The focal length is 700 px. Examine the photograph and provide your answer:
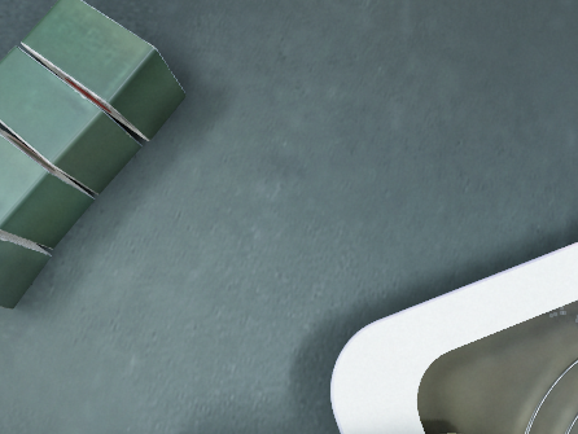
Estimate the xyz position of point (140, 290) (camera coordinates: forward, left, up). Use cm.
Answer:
(24.0, 4.7, -2.3)

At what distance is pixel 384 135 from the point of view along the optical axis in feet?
0.790

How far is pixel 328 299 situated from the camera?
23.2cm

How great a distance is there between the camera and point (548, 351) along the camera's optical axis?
7.40 inches

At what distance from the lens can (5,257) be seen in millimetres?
221

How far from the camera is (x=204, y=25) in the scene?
0.844 feet

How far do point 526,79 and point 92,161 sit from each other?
5.85 inches

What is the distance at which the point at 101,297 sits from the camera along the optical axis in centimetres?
24.1

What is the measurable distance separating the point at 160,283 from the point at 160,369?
0.027m

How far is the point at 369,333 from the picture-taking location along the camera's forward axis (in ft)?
0.640

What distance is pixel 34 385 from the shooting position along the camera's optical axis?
9.38 inches

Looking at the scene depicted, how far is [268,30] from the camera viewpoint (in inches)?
9.99

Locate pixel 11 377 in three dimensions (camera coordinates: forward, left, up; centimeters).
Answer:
(24.0, 8.7, -5.0)

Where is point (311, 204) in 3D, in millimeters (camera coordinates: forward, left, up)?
(239, -8, 5)

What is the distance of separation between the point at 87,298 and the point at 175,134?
0.062m
